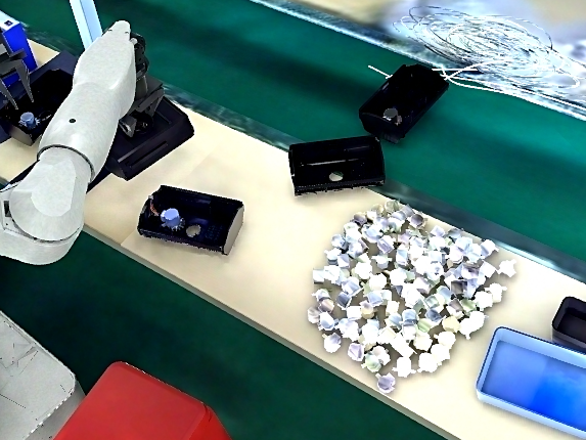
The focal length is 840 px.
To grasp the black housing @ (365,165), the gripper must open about 11 centimetres.
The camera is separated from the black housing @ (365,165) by 174 centimetres.
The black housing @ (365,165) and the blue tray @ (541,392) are 57 centimetres apart.
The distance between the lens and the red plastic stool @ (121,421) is 173 centimetres.
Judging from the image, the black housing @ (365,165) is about 19 centimetres long.
